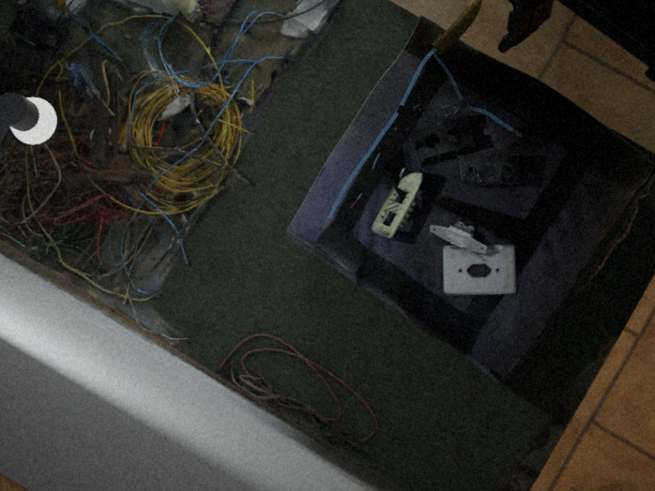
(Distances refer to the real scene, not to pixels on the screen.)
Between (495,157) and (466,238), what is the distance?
13.8cm

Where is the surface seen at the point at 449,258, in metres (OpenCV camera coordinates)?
(0.201, 0.021, 3.041)

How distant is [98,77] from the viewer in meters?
3.474

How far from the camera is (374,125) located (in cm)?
307.2

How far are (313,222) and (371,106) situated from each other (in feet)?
0.708

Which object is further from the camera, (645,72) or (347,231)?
(645,72)

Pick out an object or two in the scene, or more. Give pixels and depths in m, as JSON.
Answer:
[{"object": "blue-purple bag", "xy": [560, 182], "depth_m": 3.039}, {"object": "black outlet box", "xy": [480, 164], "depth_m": 2.994}]

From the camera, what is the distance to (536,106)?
3.058 m

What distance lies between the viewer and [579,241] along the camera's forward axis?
3042mm

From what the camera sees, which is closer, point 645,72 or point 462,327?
point 462,327

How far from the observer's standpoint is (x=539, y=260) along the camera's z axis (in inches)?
119.50

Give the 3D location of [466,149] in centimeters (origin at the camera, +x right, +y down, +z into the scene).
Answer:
(22.8, -15.7, 303.0)

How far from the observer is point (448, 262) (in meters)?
3.041

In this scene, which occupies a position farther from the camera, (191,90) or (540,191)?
(191,90)

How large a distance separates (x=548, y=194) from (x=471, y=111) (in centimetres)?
18.6

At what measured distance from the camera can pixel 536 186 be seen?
3.042 m

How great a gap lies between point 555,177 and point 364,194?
1.029 feet

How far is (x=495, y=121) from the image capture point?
3054 millimetres
